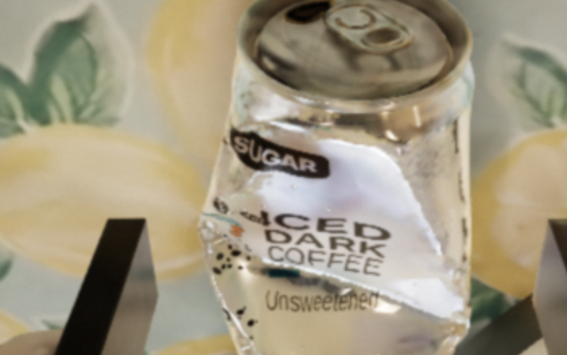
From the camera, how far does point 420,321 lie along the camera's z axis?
0.245 meters

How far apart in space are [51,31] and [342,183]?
0.309 ft

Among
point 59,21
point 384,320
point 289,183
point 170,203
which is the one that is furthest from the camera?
point 170,203

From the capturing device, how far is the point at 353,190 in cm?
18.8

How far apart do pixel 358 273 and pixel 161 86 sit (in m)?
0.078

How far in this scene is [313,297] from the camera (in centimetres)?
23.8

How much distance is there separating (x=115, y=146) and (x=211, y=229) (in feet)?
0.139

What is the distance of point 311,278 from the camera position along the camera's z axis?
9.33 inches

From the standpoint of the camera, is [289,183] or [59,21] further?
[59,21]

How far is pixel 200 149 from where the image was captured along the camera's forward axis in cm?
24.9

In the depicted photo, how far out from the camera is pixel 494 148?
9.50 inches

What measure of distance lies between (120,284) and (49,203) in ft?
0.450

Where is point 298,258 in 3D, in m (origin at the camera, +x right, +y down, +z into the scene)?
(0.004, 0.023, 0.230)

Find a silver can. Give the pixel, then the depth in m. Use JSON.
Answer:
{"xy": [337, 273], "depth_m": 0.234}

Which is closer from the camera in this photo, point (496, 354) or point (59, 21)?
point (59, 21)

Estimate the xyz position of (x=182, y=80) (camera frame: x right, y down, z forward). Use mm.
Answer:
(-29, -28, 231)

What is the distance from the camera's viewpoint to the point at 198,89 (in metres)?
0.233

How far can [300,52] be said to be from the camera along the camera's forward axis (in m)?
0.182
